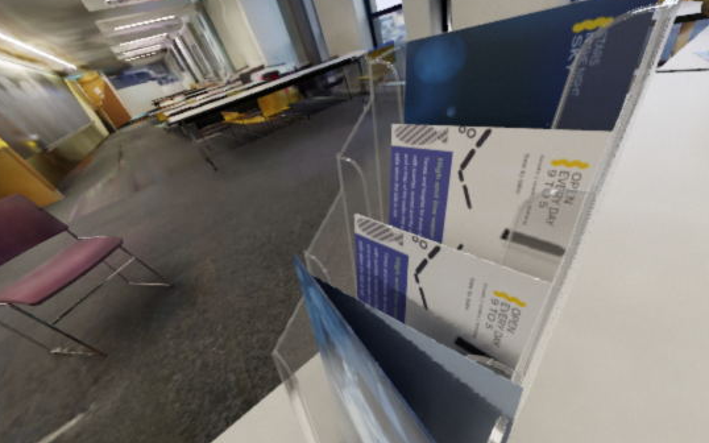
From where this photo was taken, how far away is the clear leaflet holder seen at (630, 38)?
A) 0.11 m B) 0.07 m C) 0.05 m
B

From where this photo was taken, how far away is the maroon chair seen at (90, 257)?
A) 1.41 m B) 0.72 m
A

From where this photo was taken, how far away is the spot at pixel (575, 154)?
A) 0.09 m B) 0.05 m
A

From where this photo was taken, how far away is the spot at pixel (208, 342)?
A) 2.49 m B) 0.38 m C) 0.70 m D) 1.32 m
D

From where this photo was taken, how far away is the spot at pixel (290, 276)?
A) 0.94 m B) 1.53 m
B

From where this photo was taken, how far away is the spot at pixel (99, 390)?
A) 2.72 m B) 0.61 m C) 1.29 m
C

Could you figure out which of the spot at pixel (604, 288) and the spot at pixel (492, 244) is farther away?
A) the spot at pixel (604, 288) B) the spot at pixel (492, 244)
A

